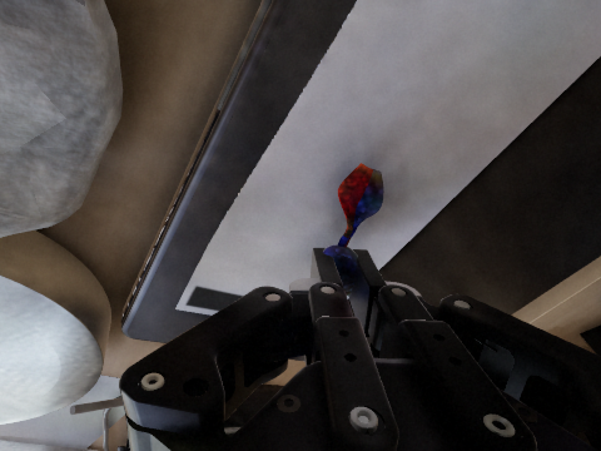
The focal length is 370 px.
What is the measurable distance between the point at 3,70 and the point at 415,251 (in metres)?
0.18

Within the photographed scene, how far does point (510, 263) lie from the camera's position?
0.757 feet

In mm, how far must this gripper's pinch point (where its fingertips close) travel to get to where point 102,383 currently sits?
218

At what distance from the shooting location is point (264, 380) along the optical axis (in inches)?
4.65

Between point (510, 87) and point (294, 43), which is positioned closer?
point (294, 43)

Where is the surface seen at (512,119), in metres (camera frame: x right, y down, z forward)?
(0.083, -0.042, 0.156)

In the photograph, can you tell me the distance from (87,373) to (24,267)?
3.28 inches

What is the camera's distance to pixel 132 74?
0.417ft

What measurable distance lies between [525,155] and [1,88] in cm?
19.1

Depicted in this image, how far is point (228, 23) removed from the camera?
0.12 m

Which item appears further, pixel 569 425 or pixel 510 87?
pixel 510 87

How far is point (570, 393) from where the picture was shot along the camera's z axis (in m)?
0.10

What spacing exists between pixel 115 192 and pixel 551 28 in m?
0.17

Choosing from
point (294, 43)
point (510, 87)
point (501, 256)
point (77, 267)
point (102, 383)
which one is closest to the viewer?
point (294, 43)

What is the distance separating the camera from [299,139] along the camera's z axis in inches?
5.51

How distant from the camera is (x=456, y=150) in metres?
0.16

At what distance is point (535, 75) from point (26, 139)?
17.0 cm

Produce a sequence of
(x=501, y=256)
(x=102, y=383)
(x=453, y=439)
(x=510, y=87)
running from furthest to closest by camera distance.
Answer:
(x=102, y=383)
(x=501, y=256)
(x=510, y=87)
(x=453, y=439)

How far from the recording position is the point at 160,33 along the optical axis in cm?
12.1

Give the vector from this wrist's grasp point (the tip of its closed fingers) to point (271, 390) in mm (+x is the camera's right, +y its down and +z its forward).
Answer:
(-43, 125, 153)

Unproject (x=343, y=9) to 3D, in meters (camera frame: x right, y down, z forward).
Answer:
(0.012, -0.065, 0.114)

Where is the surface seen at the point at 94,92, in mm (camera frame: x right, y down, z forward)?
(-57, -36, 96)

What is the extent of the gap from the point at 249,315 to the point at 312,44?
86 millimetres

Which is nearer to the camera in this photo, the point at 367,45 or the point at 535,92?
the point at 367,45

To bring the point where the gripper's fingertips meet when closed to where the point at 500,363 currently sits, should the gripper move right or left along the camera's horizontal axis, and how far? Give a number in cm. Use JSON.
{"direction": "right", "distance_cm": 4.5}

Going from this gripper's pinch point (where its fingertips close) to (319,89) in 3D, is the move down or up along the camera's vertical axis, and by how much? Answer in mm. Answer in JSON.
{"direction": "up", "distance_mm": 66}

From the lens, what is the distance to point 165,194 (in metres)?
0.17
